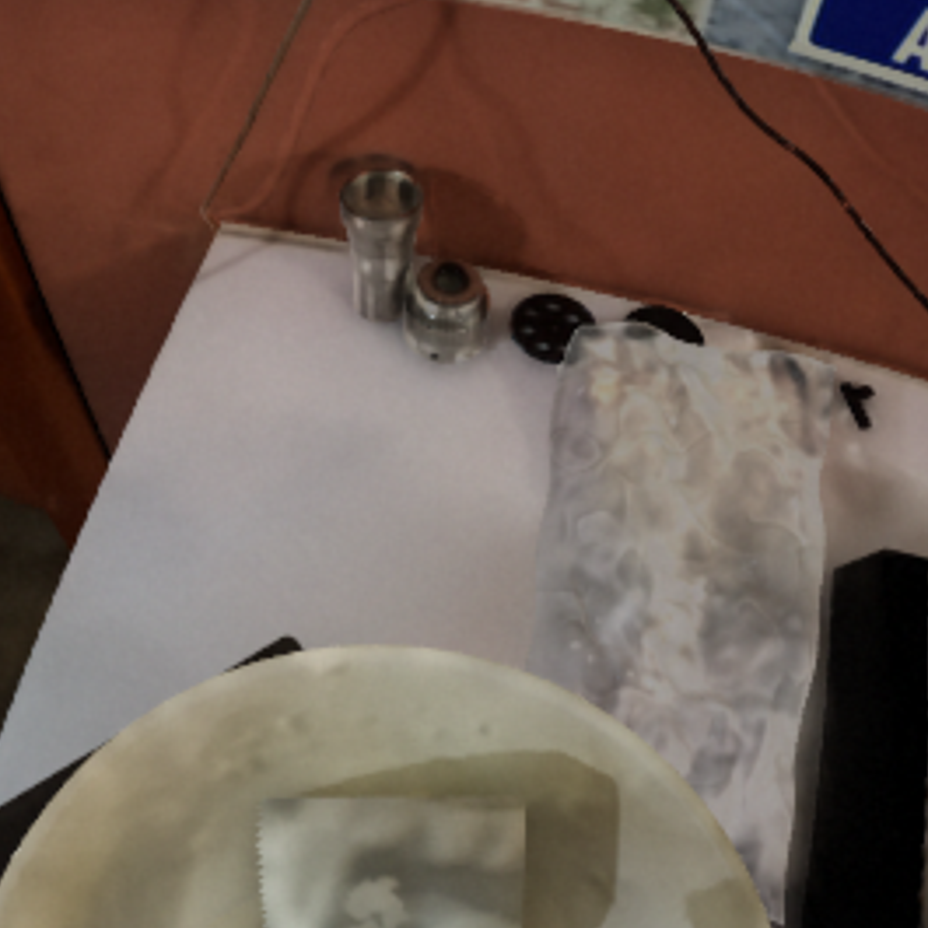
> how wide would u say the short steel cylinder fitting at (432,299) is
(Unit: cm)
5.8 cm
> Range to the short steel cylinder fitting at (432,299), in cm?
64.0 cm
